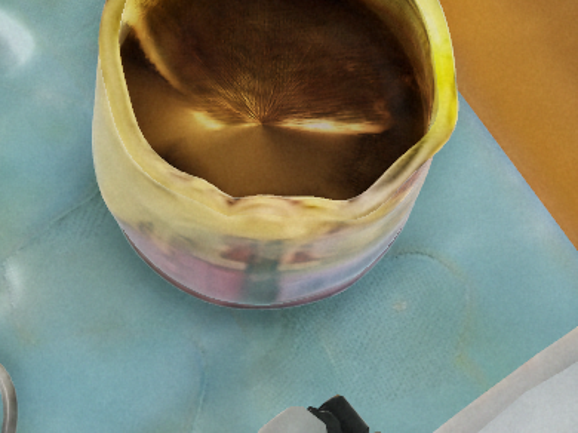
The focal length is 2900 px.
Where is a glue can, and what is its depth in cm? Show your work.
Pixel: (337, 49)
Edge pixels: (94, 100), (457, 100)
Span in pixels = 457 - 94 = 363 px
Real span ≈ 6.7 cm
Distance from the camera = focal length × real span / span in pixels = 2900 × 6.7 / 363 = 53.5 cm
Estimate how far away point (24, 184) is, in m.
0.60
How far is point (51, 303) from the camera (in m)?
0.59
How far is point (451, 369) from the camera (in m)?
0.59
